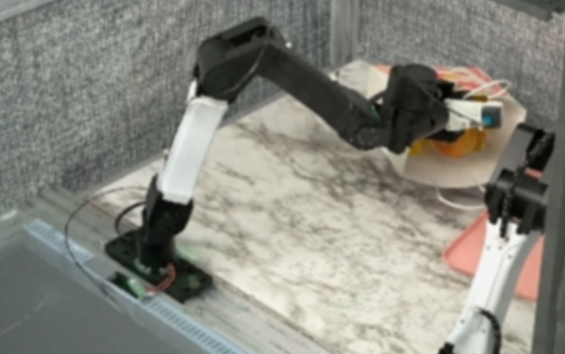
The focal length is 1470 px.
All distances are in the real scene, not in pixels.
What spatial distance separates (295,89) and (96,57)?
1.620 ft

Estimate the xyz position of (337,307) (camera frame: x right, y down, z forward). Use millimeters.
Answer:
(87, 206, 2312)

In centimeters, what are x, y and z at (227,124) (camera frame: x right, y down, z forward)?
(-10.4, -9.8, 278.0)

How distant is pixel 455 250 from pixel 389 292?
157 mm

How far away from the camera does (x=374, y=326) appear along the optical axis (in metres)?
2.27

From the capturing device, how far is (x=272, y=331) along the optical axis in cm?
226.5

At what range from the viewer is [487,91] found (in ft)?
8.18

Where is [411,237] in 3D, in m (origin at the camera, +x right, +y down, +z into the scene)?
(0.218, 0.102, 2.471)

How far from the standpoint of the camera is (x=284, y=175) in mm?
2633

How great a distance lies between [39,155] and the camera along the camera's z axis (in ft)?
8.38

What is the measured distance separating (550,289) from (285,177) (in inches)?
51.55

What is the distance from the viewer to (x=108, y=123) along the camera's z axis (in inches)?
104.31

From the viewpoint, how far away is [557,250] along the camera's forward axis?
133.0 cm

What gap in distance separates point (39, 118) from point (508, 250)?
946 millimetres

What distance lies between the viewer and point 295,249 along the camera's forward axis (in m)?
2.44

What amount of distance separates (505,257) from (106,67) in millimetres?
943

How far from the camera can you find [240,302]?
2328 mm
